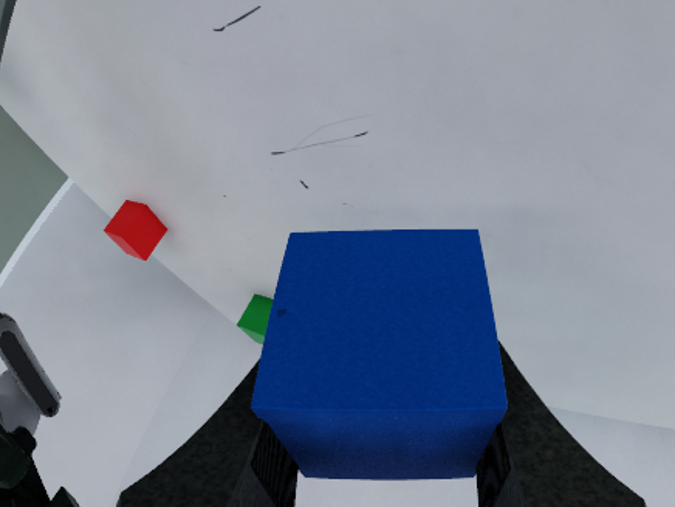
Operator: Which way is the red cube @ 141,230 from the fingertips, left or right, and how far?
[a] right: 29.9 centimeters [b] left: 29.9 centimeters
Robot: [b] left: 29.9 centimeters
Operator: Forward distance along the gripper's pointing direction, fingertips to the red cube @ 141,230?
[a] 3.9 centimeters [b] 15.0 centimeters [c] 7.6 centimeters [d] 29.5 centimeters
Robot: [d] 29.5 centimeters
